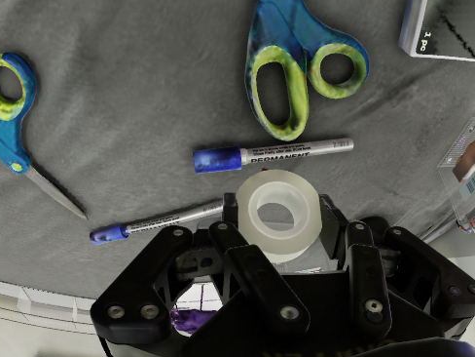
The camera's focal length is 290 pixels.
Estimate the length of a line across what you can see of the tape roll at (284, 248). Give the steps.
Real size ≈ 5.2 cm
Edges: (246, 180), (310, 244)
Size in the image = sqrt((310 - 246)^2 + (244 - 180)^2) = 91 px
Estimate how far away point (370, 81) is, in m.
0.186
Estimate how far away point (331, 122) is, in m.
0.214
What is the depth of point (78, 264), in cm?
36.3
